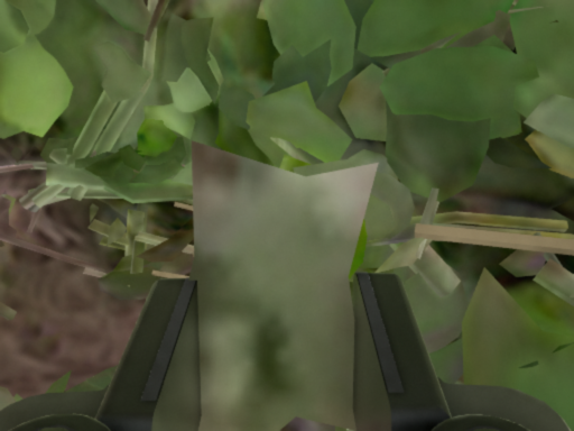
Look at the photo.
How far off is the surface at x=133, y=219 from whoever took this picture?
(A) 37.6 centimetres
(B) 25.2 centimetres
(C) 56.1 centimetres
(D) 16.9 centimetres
(B) 25.2 centimetres
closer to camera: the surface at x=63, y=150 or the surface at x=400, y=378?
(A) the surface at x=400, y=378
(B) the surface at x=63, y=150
(A) the surface at x=400, y=378
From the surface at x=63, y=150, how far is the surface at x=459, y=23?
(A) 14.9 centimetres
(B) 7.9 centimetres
(A) 14.9 centimetres
